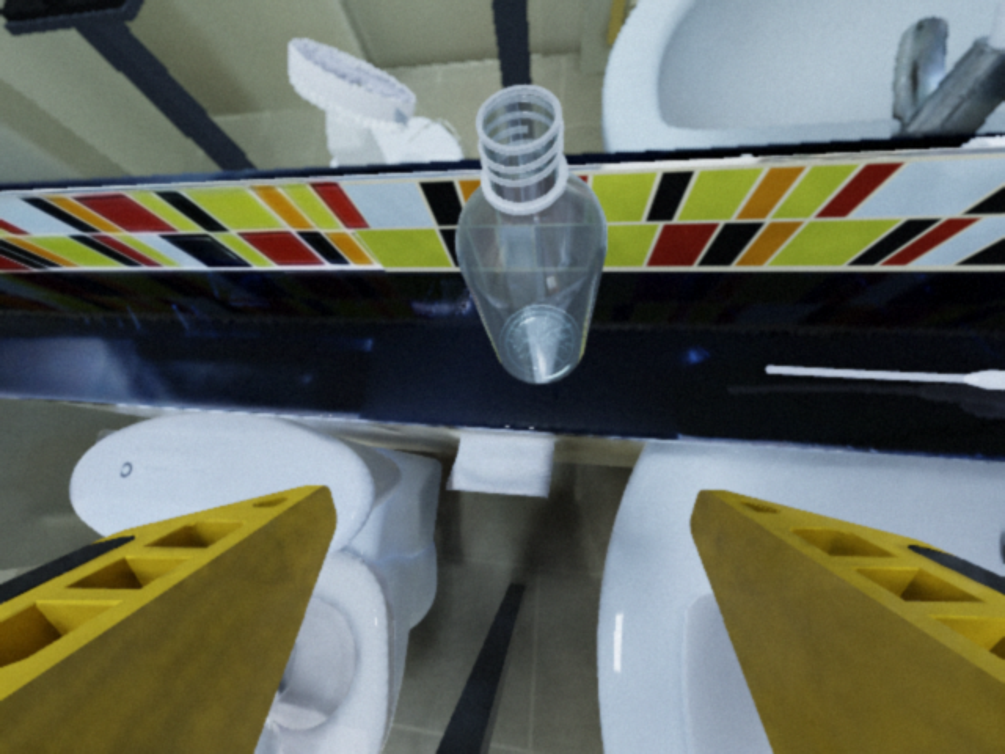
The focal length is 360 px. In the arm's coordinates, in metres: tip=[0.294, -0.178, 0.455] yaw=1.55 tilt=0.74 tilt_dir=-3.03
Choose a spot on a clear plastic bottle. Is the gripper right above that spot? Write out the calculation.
Clear plastic bottle: at (542, 220)
Spot straight below the gripper: (544, 488)
Error right in the image: about 0.010 m
Error up in the image: about 0.094 m
Image right, in the arm's axes = (cos(yaw), sin(yaw)) = (cos(1.55), sin(1.55)) = (0.021, 1.000)
Image up, in the arm's axes = (-sin(yaw), cos(yaw)) = (-1.000, 0.021)
Move = error right * image right + error up * image up = 0.010 * (0.021, 1.000) + 0.094 * (-1.000, 0.021) = (-0.094, 0.012) m
New position = tip + move = (0.294, -0.178) + (-0.094, 0.012) = (0.200, -0.166) m
Length of the move = sqrt((-0.094)^2 + 0.012^2) = 0.095 m
Lined up (within 0.02 m)? 0.095 >= 0.02, so no
